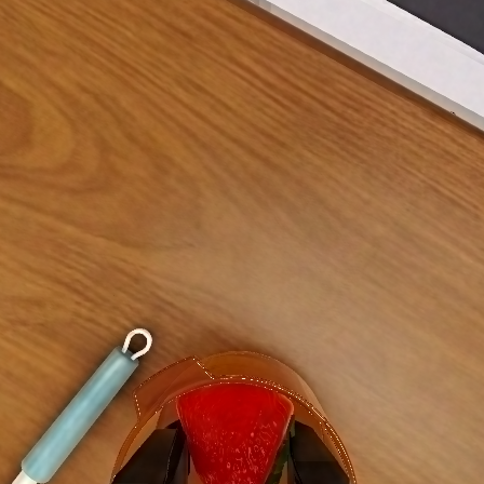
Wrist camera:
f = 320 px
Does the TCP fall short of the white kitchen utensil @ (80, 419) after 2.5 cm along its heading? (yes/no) No.
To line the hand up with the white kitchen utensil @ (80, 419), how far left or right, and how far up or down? Left 6.6 cm and up 0.7 cm.
